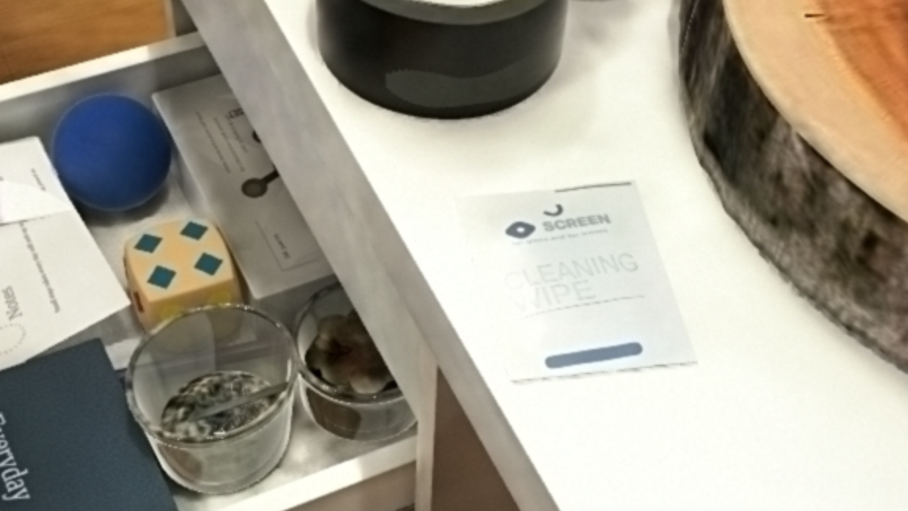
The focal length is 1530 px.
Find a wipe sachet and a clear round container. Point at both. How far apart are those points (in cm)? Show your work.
Wipe sachet: at (599, 249), depth ≈ 53.8 cm
Clear round container: at (200, 337), depth ≈ 76.3 cm
Difference across the image ≈ 18.8 cm
Depth difference = 76.3 - 53.8 = 22.5 cm
Distance = sqrt(difference across the image^2 + depth difference^2) = sqrt(18.8^2 + 22.5^2) = 29.3 cm
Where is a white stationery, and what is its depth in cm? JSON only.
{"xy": [49, 271], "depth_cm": 79.9}
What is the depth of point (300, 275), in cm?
79.6
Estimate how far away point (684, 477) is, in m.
0.49
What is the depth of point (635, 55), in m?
0.60
